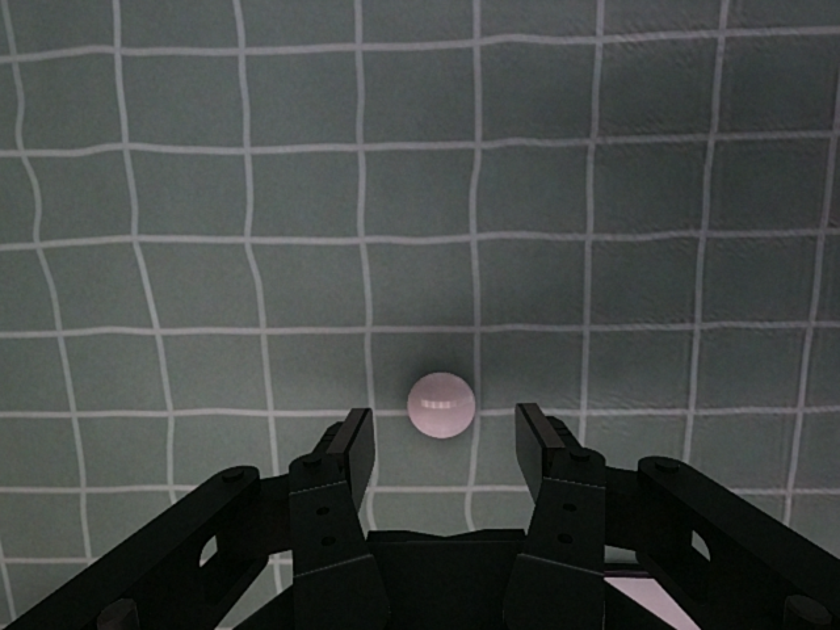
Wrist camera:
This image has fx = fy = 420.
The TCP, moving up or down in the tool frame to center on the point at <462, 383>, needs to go 0.9 cm up.
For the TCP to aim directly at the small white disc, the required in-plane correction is 0.6 cm left and 0.3 cm up.
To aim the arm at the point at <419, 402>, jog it 1.0 cm left and 0.1 cm up.
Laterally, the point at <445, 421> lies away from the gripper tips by 0.1 cm right.
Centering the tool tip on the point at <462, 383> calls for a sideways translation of 0.8 cm right.
